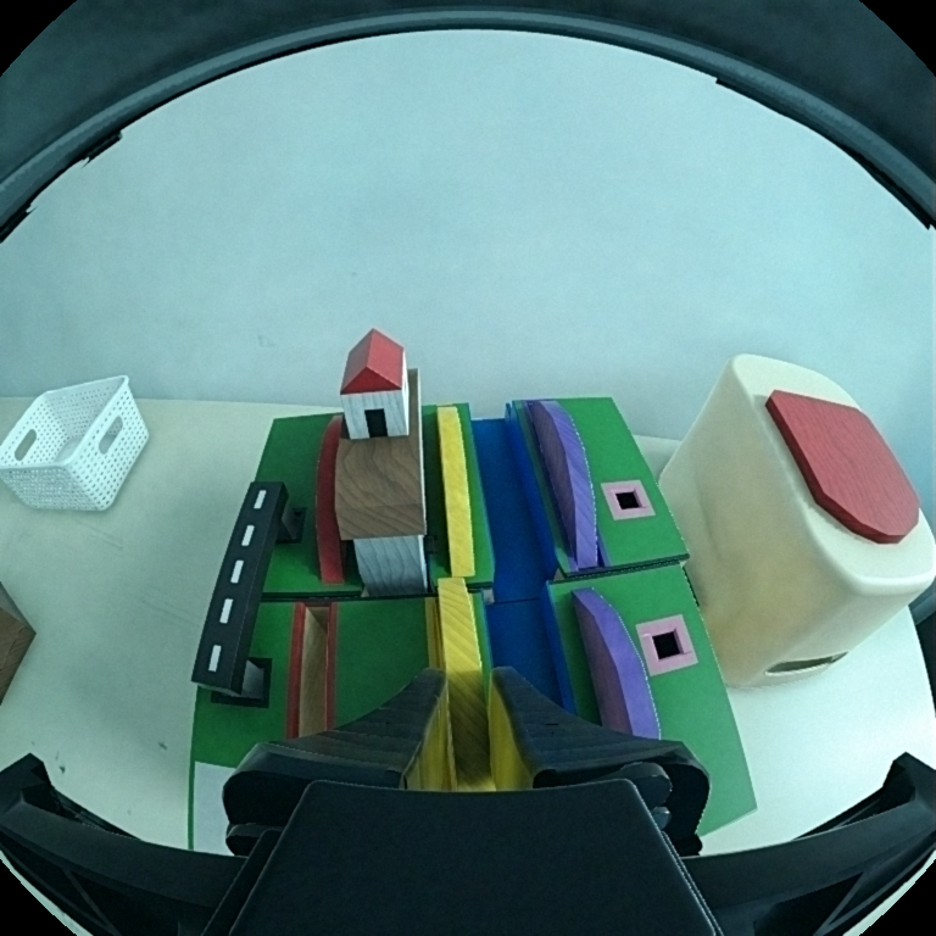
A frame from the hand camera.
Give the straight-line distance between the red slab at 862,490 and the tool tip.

10.2 inches

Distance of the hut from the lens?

5.9 inches

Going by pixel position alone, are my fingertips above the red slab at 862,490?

no

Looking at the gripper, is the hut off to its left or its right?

left

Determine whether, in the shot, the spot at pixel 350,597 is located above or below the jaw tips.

above

